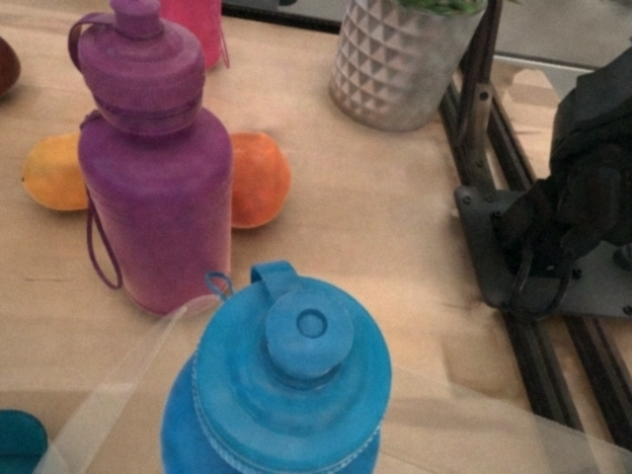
How far are the spot at pixel 264,83 and the purple bottle at 175,232 from each other? Use inches. Tell me briefly.
12.2 in or so.
Estimate how far from the lens the spot at pixel 50,289 is. Use inches. Tell me briefly.
It's about 11.2 in away.
Work out how far the spot at pixel 510,114 is from the spot at pixel 10,213. Use inches. Tell me briefly.
It comes to 20.9 in.
Camera distance of the spot at pixel 284,71? Use inches. Tell me briefly.
It's about 19.2 in away.
What's nearer the camera in this picture, the purple bottle at 175,232 or the spot at pixel 510,114? Tell me briefly.
I'd say the purple bottle at 175,232.
In terms of distance from the camera, does the spot at pixel 10,213 exceed the spot at pixel 264,83?
nope
